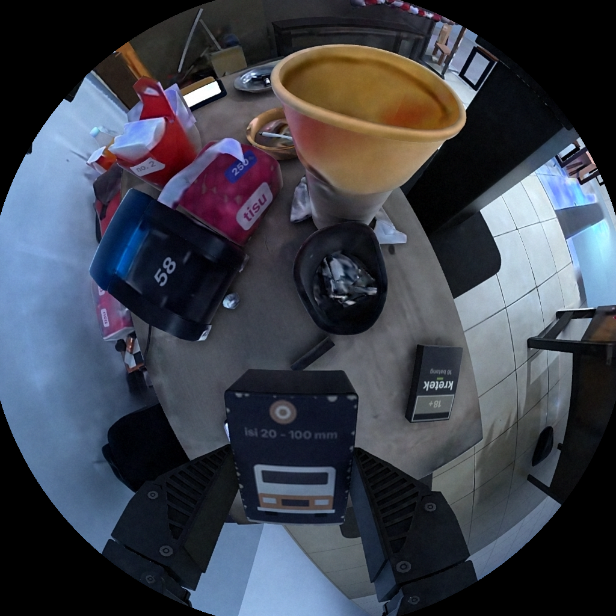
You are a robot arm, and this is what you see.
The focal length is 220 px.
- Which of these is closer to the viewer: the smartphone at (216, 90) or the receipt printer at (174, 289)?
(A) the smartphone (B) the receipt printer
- (B) the receipt printer
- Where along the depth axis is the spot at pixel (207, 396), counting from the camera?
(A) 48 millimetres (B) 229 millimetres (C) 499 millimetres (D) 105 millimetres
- (B) 229 millimetres
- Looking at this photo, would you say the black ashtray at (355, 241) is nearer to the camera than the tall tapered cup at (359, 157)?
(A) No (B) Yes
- (A) No
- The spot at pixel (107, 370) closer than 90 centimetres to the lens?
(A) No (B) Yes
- (B) Yes
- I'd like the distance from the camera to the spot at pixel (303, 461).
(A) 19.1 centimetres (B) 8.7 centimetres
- (B) 8.7 centimetres
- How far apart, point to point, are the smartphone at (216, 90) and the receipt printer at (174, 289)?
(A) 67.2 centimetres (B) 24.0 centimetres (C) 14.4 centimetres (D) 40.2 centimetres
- (D) 40.2 centimetres
